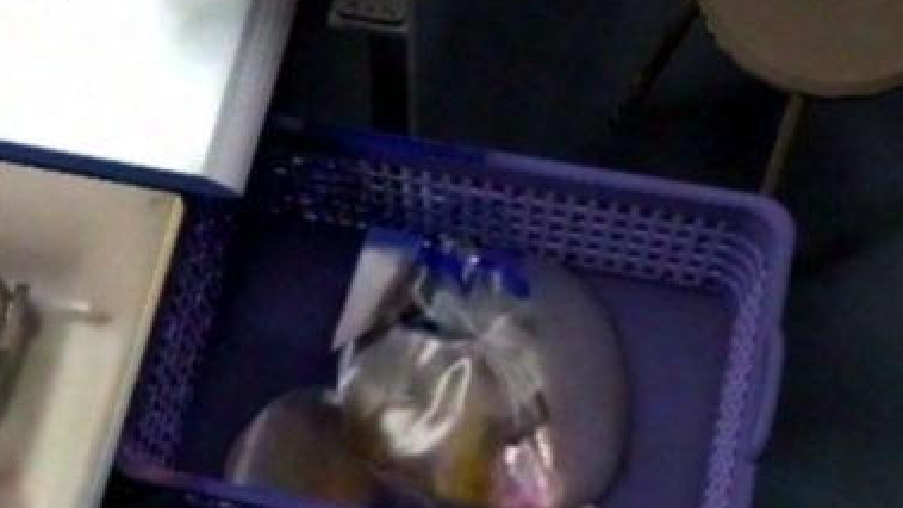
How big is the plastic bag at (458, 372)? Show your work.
Physical span ~ 31.4 cm
Endpoints: (341, 353), (628, 400)
Apparent span = sqrt((628 - 341)**2 + (400 - 353)**2) = 291 px
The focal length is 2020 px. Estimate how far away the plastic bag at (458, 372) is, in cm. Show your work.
Depth = focal length * physical span / apparent span = 2020 * 31.4 / 291 = 218.0 cm
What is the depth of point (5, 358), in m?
1.912
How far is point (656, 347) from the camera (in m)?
2.215
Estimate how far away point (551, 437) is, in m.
2.139
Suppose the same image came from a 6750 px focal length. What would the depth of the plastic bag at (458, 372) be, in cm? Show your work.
Depth = focal length * physical span / apparent span = 6750 * 31.4 / 291 = 728.4 cm
